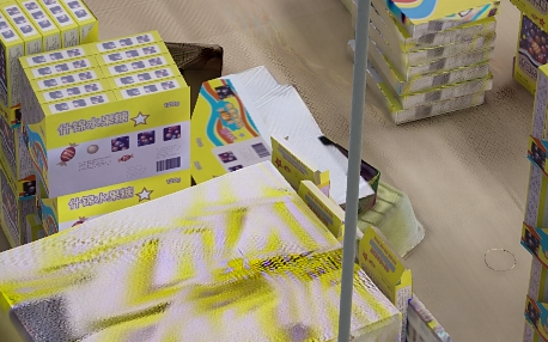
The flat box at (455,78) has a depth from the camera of 12.6 feet.
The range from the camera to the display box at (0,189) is 11.8 feet.
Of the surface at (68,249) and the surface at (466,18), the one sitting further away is the surface at (466,18).
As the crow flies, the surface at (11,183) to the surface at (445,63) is 2.5 feet.
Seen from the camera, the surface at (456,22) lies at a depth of 12.4 feet.
